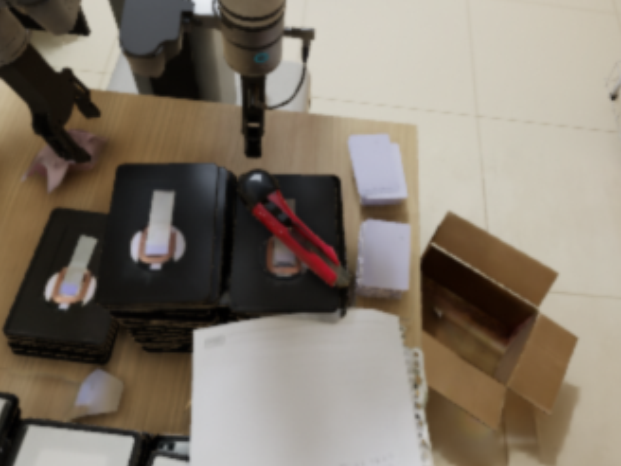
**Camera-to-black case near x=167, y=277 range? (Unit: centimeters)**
That's 50.7 centimeters.

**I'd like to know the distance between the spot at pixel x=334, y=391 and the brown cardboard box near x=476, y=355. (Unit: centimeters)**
About 99.2 centimeters, straight-line.

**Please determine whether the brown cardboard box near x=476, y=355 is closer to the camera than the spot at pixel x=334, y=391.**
No

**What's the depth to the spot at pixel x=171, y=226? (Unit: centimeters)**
53.3 centimeters.

